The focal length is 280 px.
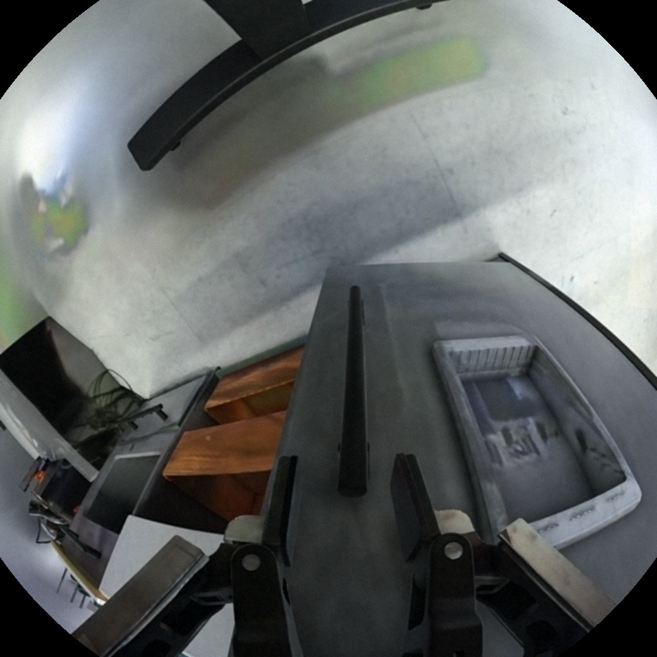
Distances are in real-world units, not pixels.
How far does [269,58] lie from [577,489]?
0.54 meters

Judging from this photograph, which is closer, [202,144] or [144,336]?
[202,144]

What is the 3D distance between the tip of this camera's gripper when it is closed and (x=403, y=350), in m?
0.14

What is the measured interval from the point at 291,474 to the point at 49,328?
106.1 cm

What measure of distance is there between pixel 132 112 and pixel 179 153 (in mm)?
174

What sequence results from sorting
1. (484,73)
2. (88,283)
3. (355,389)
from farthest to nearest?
(88,283), (484,73), (355,389)

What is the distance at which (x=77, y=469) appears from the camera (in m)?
0.61

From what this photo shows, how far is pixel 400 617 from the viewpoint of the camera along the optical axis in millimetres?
63

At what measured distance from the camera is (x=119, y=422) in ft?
2.19

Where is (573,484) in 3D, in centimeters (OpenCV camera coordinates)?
(15.7, 10.0, 10.6)

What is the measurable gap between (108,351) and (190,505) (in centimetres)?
56.9

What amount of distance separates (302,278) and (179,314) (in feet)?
1.00

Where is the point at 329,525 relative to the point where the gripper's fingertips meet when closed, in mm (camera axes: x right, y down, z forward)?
(-7, 38, 10)

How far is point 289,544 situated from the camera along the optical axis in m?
0.06

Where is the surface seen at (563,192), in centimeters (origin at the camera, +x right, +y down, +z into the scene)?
(46.2, -26.7, 35.7)

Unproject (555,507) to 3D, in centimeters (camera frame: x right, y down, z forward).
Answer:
(13.6, 10.7, 9.9)

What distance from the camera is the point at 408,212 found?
429 mm

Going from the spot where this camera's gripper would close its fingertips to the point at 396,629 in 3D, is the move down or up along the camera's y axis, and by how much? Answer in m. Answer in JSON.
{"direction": "down", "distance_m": 0.062}

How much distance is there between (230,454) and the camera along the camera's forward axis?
1.109 ft

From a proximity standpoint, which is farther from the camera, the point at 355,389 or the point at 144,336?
the point at 144,336

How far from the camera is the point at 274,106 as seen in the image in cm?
34.9

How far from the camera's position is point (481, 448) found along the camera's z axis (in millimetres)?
121

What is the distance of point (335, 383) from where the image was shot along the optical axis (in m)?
0.20

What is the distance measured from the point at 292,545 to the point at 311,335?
199 millimetres

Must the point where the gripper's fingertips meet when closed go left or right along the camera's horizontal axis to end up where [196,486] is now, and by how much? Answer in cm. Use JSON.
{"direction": "left", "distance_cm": 24.8}

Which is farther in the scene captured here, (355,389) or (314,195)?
(314,195)

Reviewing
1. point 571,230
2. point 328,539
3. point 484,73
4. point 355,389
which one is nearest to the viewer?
point 328,539
